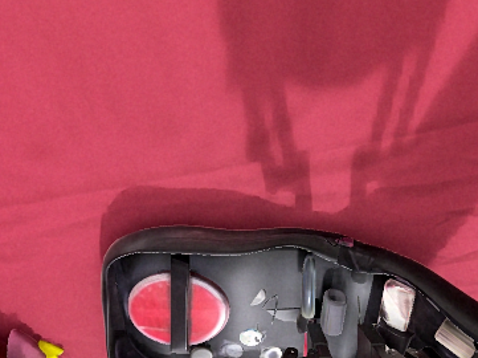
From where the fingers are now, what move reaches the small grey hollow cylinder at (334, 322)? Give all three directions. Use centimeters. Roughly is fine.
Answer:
left: 0 centimetres, up: 1 centimetre, forward: 1 centimetre
